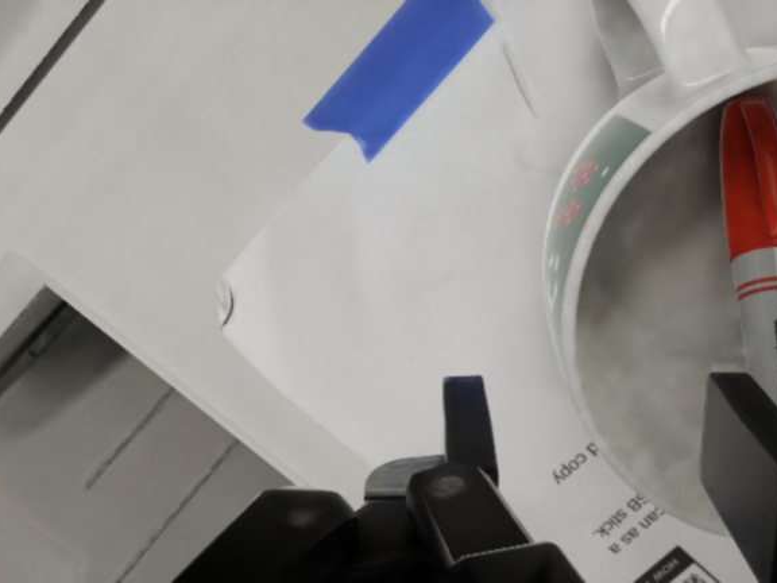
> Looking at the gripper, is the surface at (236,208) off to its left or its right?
Left.
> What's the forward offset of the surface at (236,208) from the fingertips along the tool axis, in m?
0.139 m.
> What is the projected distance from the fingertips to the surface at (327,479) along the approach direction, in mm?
139 mm.
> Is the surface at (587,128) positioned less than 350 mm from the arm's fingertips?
Yes.
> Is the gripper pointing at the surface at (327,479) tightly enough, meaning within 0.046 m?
No.
